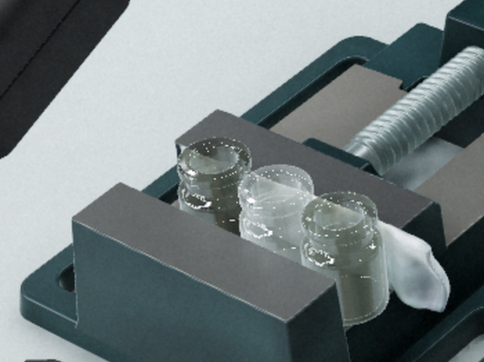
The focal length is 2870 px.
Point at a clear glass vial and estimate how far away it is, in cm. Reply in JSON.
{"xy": [358, 277], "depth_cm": 73.6}
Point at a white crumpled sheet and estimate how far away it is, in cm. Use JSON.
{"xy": [405, 252], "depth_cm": 73.8}
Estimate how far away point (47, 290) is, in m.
0.80
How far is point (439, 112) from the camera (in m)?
0.80
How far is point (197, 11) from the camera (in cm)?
92.1
